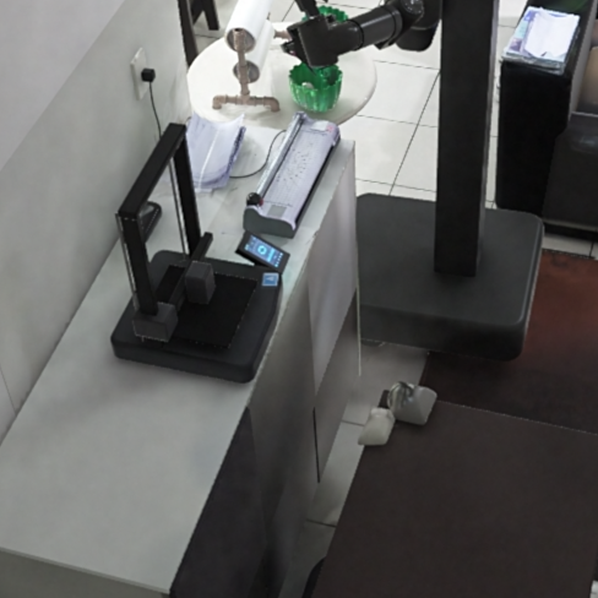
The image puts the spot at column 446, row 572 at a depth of 9.3 ft.
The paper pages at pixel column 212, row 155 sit 11.2 ft from the camera.
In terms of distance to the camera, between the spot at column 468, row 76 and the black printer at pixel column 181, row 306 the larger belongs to the spot at column 468, row 76.
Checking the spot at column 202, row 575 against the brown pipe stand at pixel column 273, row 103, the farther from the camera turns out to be the brown pipe stand at pixel column 273, row 103.
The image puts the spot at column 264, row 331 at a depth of 9.5 ft.
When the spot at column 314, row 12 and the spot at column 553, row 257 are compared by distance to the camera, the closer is the spot at column 314, row 12.
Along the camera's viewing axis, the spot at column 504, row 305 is 13.2 ft out.
